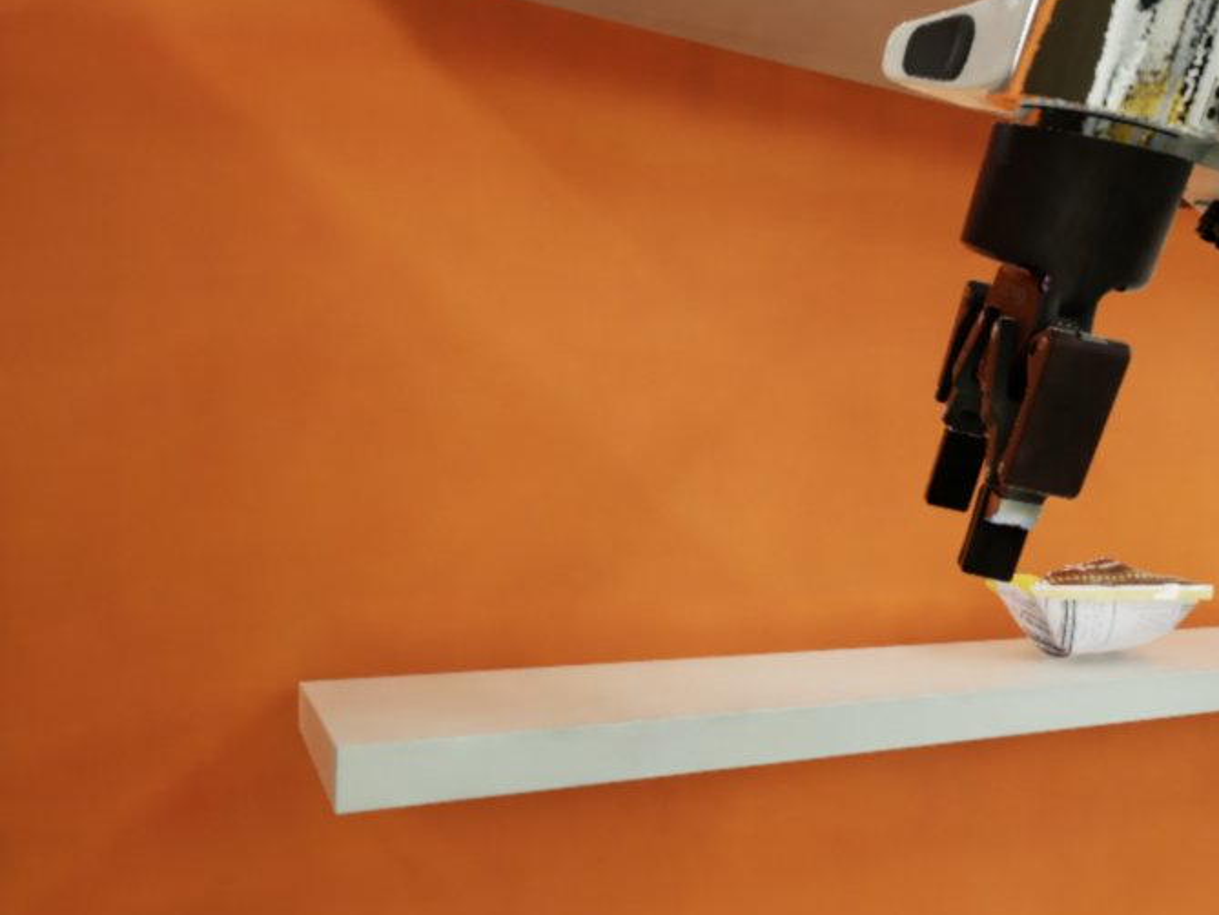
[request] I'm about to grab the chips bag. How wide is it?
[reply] approx. 6.2 centimetres
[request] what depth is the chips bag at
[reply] approx. 62.5 centimetres
